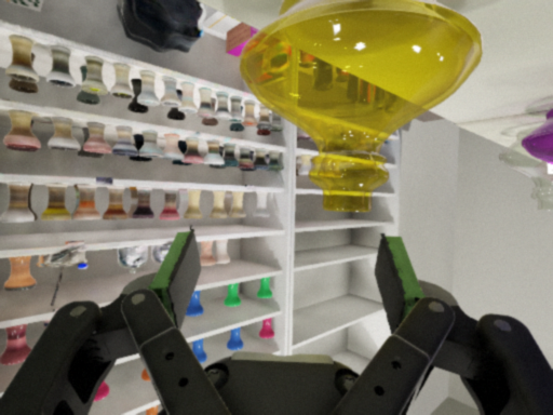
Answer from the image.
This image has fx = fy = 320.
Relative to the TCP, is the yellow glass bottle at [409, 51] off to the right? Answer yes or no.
Yes.

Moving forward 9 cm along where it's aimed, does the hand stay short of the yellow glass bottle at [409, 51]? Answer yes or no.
No.

